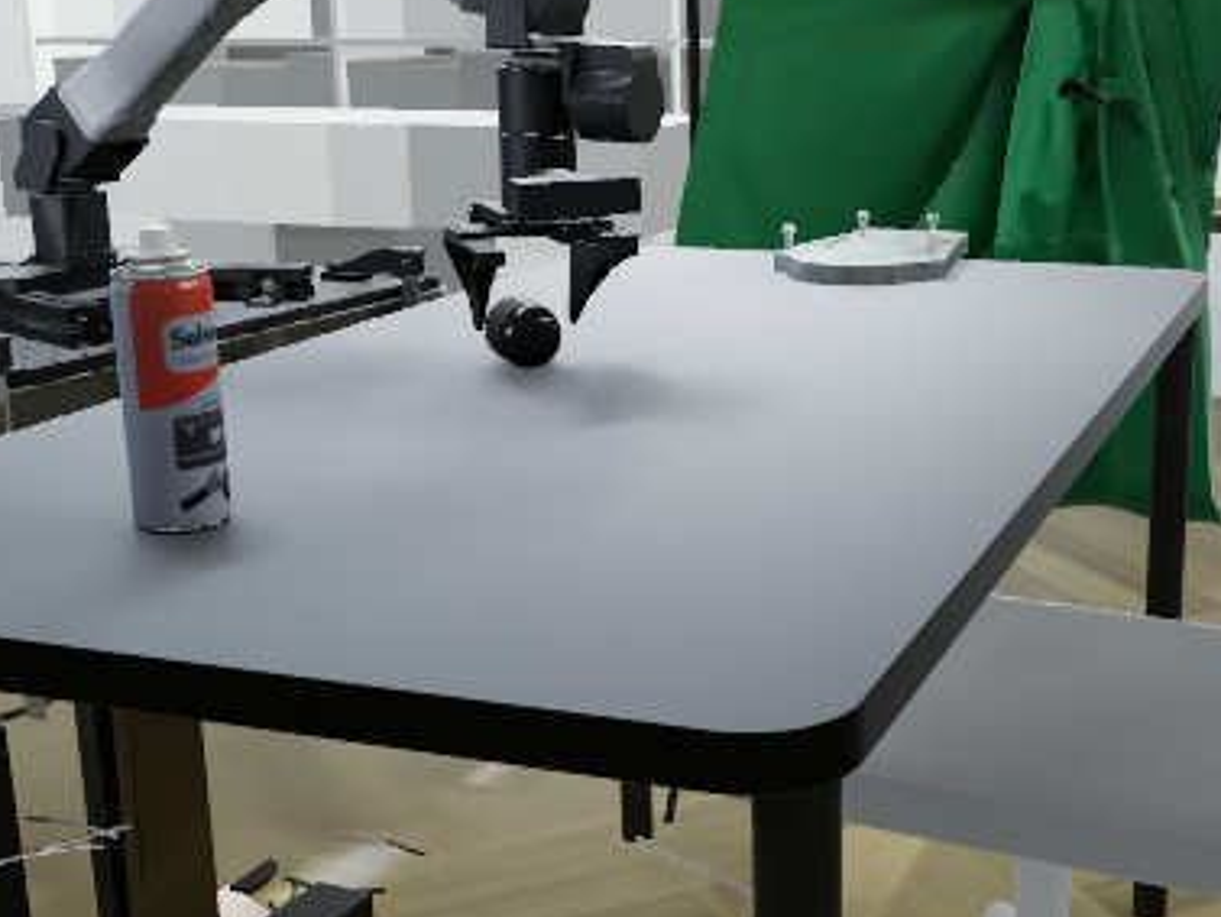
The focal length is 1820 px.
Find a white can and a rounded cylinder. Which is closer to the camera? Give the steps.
White can: at (170, 296), depth ≈ 96.3 cm
Rounded cylinder: at (510, 338), depth ≈ 140.0 cm
Compare the depths: 96.3 < 140.0
Closer to the camera: white can
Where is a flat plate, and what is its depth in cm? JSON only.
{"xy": [892, 264], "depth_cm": 180.7}
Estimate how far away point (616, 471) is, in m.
1.122
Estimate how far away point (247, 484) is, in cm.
109.7
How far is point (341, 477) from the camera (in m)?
1.110
